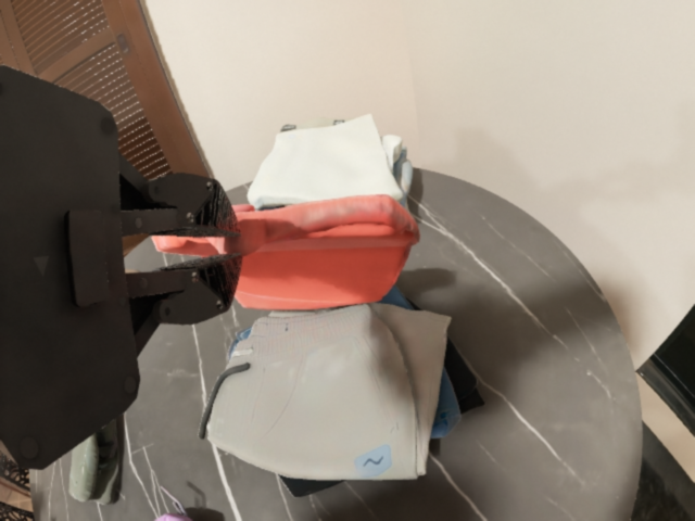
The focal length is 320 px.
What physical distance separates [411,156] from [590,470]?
1.304 m

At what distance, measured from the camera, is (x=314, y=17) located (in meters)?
0.828

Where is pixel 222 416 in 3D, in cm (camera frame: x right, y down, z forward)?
(-14.8, 18.4, 32.4)

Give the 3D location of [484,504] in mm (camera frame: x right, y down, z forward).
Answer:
(159, 283, 269)

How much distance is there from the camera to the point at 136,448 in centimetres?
38.3

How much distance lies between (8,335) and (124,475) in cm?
55.6

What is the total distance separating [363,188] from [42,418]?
1.687ft

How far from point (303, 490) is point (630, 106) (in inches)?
35.20

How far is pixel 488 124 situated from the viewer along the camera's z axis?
885mm

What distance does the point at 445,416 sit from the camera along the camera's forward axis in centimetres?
31.0

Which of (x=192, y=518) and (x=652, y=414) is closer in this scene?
(x=192, y=518)

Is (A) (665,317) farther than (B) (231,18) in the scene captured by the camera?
No

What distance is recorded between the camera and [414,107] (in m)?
1.196

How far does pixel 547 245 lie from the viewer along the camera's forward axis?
524 mm

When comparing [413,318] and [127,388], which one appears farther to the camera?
[413,318]

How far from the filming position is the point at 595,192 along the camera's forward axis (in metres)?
0.628

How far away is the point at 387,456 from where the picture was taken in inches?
10.91

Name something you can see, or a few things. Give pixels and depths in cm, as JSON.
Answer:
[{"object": "purple drawstring shorts", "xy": [175, 518], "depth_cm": 26.0}, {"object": "blue denim shorts", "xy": [446, 395], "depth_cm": 33.0}, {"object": "grey shorts", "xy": [353, 398], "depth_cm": 33.2}]
